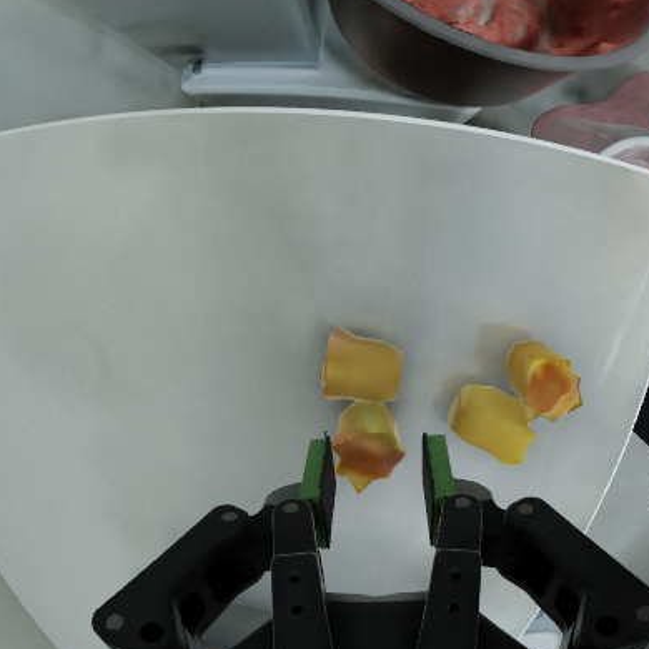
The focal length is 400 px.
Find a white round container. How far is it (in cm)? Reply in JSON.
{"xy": [608, 152], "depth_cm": 36.6}
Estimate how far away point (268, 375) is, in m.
0.19
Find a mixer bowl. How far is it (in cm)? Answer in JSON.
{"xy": [446, 57], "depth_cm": 38.2}
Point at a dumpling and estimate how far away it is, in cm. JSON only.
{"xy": [381, 451], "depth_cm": 15.4}
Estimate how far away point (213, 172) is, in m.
0.16
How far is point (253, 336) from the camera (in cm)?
18.2
